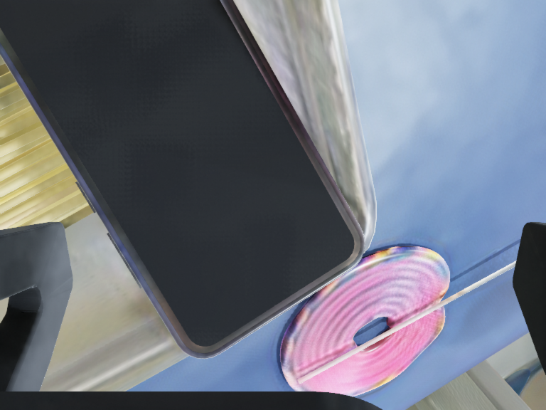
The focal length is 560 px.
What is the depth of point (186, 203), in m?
0.195
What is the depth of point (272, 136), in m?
0.201
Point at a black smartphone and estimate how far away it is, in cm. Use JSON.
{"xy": [254, 204], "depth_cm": 20.0}
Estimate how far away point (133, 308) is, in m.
0.219
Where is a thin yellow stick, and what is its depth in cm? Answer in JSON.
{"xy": [18, 142], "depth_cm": 21.2}
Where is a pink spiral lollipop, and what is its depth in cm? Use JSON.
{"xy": [310, 357], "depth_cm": 40.6}
